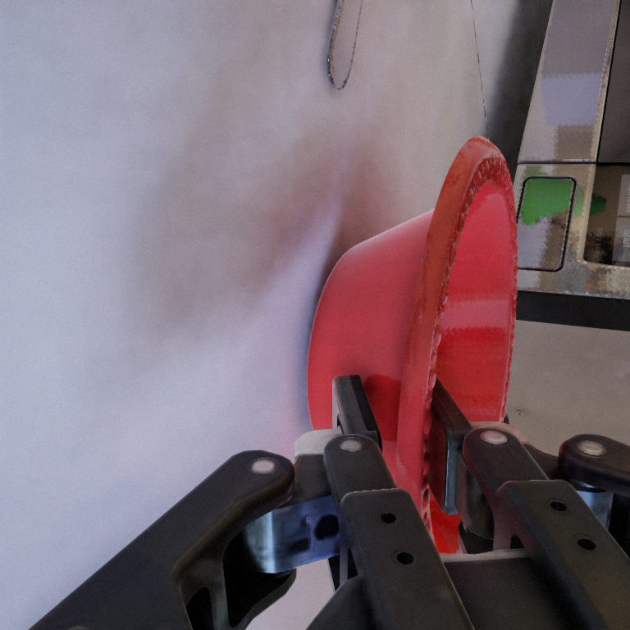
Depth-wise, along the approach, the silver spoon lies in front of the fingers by 5.1 cm.
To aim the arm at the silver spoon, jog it 0.6 cm to the left and 10.5 cm up.
